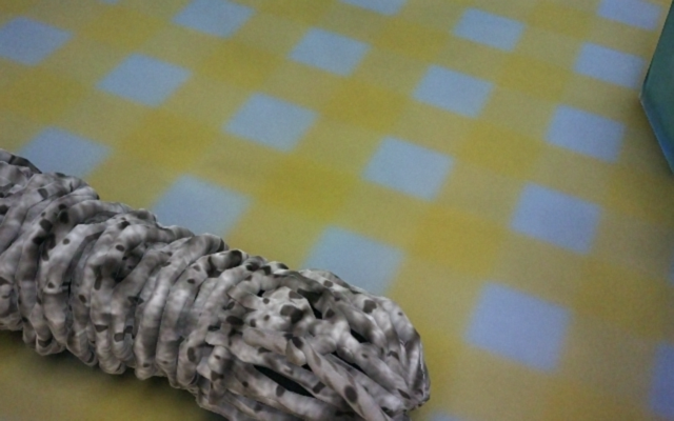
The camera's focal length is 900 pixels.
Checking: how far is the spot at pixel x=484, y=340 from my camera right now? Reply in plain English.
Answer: The spot at pixel x=484, y=340 sits about 10.4 in away.
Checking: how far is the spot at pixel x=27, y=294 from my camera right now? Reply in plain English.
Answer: The spot at pixel x=27, y=294 sits about 8.6 in away.
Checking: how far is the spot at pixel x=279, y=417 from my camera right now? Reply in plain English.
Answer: The spot at pixel x=279, y=417 sits about 8.3 in away.
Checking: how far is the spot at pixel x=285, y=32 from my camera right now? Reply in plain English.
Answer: The spot at pixel x=285, y=32 sits about 14.9 in away.
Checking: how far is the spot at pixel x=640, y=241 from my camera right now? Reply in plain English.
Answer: The spot at pixel x=640, y=241 sits about 12.0 in away.
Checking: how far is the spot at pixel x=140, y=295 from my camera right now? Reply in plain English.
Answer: The spot at pixel x=140, y=295 sits about 8.6 in away.
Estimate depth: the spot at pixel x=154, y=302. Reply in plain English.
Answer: Depth: 8.4 in.
